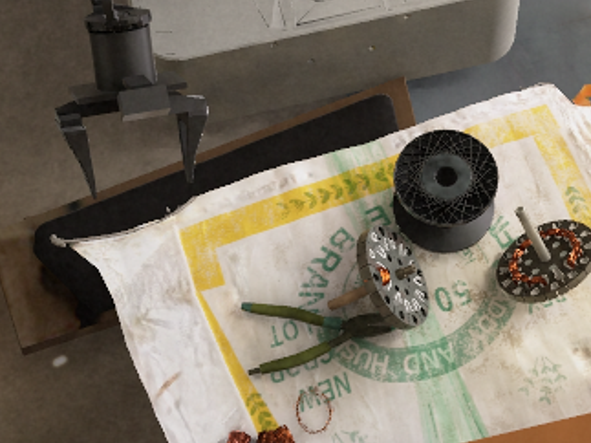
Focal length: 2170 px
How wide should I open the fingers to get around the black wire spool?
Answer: Around 12 centimetres across.
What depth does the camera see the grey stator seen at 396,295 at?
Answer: The depth is 245 centimetres.
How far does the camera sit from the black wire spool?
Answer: Roughly 249 centimetres.
